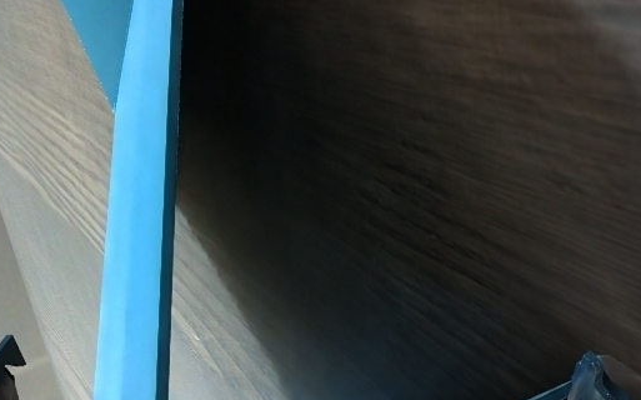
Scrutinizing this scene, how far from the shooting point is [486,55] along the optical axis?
6.47 inches

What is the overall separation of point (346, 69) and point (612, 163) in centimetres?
7.7

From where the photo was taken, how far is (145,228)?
0.184m

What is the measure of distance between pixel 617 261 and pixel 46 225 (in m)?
0.544

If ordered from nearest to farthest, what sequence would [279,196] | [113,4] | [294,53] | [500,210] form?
1. [500,210]
2. [294,53]
3. [279,196]
4. [113,4]

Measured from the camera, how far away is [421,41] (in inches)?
7.09

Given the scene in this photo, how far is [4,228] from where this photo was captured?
2.781 ft

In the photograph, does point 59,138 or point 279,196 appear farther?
point 59,138

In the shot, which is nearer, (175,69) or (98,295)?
(175,69)

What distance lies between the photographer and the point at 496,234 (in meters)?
0.180

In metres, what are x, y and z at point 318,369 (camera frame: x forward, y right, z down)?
(0.287, -0.001, 0.051)

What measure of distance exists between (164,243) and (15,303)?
30.12 inches

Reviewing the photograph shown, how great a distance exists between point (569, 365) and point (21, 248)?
27.35 inches

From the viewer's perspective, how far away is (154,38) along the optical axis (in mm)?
203

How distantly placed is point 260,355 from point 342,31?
0.515ft

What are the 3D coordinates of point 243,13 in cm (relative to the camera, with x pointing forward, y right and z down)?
(24.7, -2.0, -4.8)

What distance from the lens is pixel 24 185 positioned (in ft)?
2.205

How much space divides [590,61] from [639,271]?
0.110 ft

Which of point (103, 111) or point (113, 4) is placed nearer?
point (113, 4)

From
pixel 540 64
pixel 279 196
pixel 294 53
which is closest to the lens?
pixel 540 64

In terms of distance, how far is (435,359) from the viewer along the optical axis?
21.8 centimetres

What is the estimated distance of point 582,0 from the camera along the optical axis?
14.0cm

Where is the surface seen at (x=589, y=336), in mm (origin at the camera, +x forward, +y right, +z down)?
(165, 46, 24)
